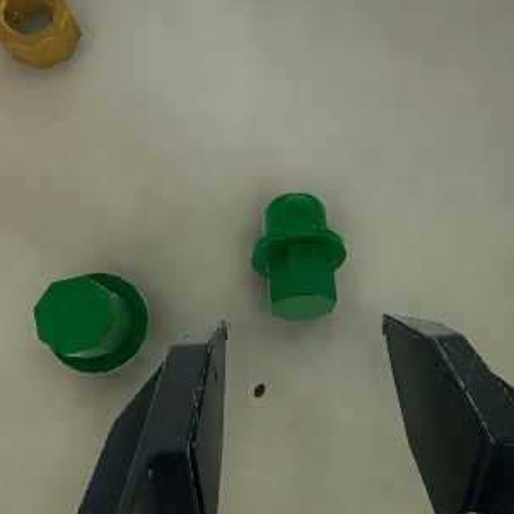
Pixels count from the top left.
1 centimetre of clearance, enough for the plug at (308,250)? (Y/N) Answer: N
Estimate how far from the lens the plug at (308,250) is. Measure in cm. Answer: 11.1 centimetres
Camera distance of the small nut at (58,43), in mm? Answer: 134 millimetres
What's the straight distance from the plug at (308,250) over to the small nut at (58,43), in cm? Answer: 10.2 centimetres
